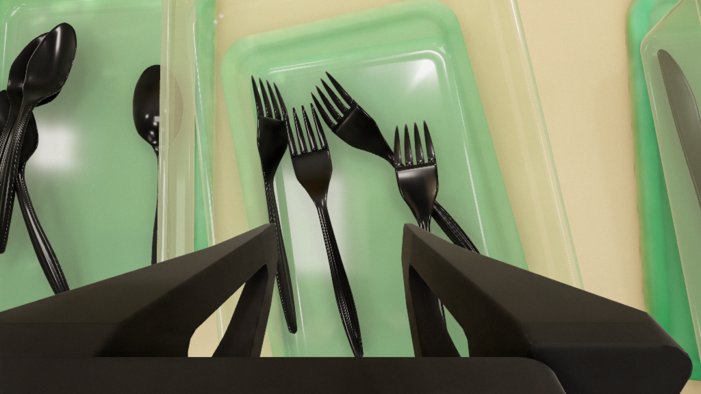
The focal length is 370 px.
Prompt: For this image, determine the depth of the black spoon near (48, 64).
Response: 226 mm

Prompt: How far is it, along the gripper's heading, from the fingertips to the black fork near (353, 133)?
Response: 104 mm

Prompt: sideways offset the black spoon near (48, 64) vs gripper
Response: 182 mm left

Prompt: Does the spot at pixel (4, 145) appear on the left or right relative to the tool tip?
Response: left

Prompt: Give the horizontal offset in the image from the fingertips to the black fork near (353, 133).
Response: 5 mm right

